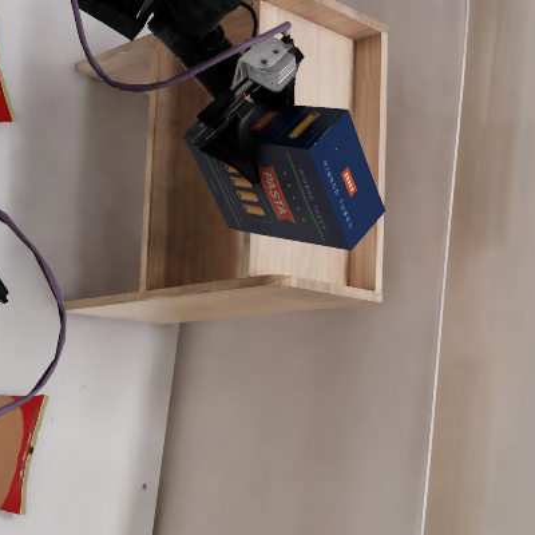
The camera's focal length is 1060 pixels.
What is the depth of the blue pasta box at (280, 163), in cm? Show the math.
Real size: about 17.1 cm
Opposite edges: (258, 103), (310, 243)
Size in pixels = sqrt((310 - 258)^2 + (243 - 103)^2) = 149 px
Depth = focal length * real size / size in pixels = 1060 * 17.1 / 149 = 121.7 cm
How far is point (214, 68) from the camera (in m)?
1.132
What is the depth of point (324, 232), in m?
1.195
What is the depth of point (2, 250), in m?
1.582
